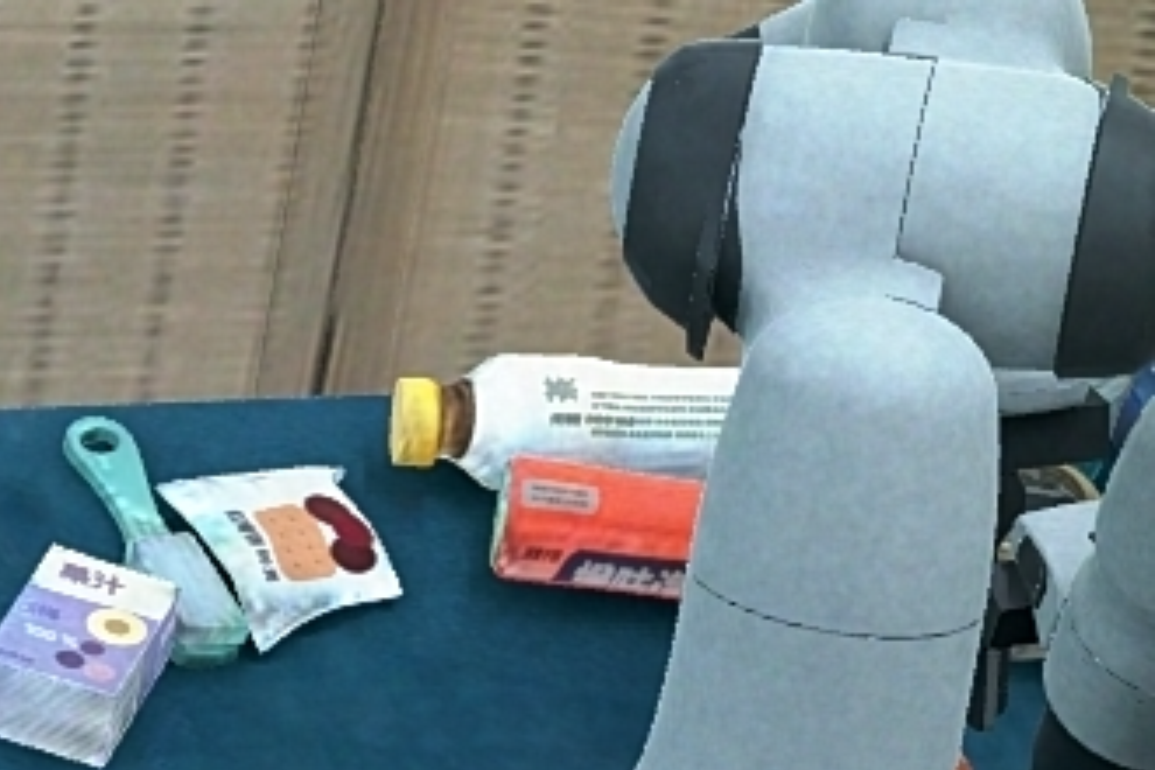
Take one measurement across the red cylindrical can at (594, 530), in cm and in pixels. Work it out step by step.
Real size ≈ 5.3 cm
Edges: (586, 587), (603, 469)
Apparent size = √((603 - 586)² + (587 - 469)²) = 119 px
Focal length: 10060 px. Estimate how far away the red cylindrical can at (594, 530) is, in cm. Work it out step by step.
Distance = focal length × real size / apparent size = 10060 × 5.3 / 119 = 448.1 cm
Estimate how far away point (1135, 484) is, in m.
3.95
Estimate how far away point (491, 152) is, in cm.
520.1
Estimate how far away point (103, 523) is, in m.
4.50
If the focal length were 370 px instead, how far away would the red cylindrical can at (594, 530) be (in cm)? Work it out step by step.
Distance = focal length × real size / apparent size = 370 × 5.3 / 119 = 16.5 cm
